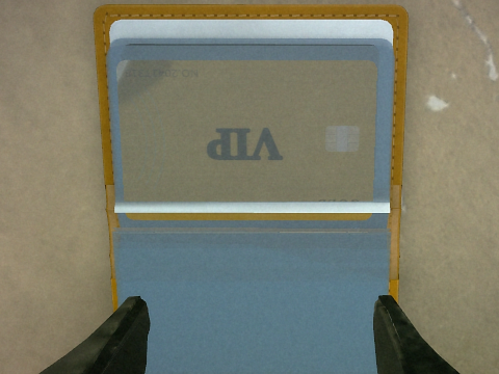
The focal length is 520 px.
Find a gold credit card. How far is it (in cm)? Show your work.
Pixel: (280, 217)
Endpoints: (127, 216), (370, 216)
Apparent span = 370 - 127 = 243 px
Physical span ≈ 8.4 cm
Distance = focal length · physical span / apparent span = 520 · 8.4 / 243 = 18.0 cm
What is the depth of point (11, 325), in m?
0.198
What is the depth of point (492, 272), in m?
0.194
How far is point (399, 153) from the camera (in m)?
0.182
